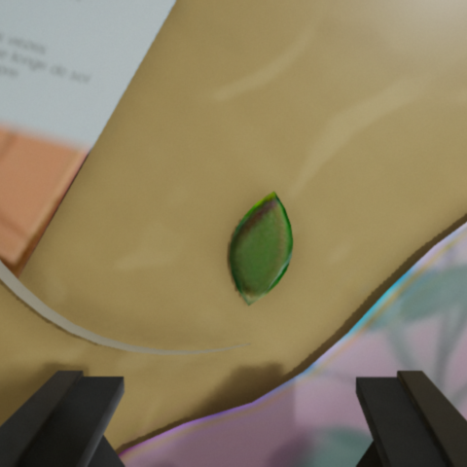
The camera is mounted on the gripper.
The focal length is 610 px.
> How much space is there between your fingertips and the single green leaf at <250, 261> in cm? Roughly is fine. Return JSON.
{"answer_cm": 6}
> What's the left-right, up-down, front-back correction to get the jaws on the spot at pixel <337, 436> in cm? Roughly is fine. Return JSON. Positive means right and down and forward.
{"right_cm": 3, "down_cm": 3, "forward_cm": 6}
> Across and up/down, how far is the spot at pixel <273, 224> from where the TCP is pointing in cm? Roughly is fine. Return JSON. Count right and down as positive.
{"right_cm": 1, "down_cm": -3}
